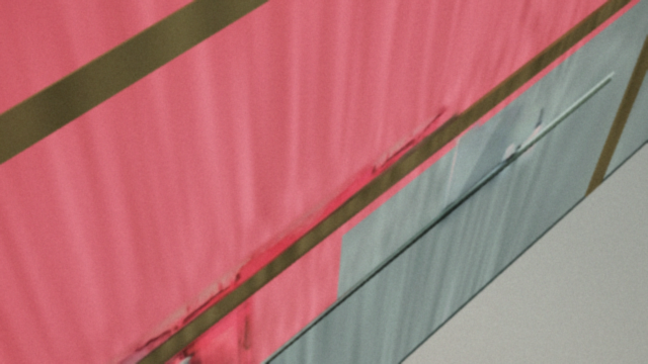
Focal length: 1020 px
Prompt: Give me the depth of point <349, 294>. Answer in a sentence.
Response: Seen from the camera, point <349, 294> lies at a depth of 2.53 meters.

Prompt: Give the depth of point <592, 94> relative to the camera. Answer in a sentence.
Response: As far as I can tell, point <592, 94> is 2.99 meters from the camera.

Prompt: Depth to point <458, 205>, please. Answer in a sentence.
Response: Measured from the camera, point <458, 205> is 2.72 meters away.

Prompt: Could you tell me how far apart point <307, 331> and point <552, 125> really are? Answer in a sentence.
Response: As the crow flies, point <307, 331> to point <552, 125> is 0.97 meters.

Prompt: So how far is point <326, 314> from point <515, 156>? Answer in a sentence.
Response: In the real scene, point <326, 314> and point <515, 156> are separated by 0.74 meters, point to point.

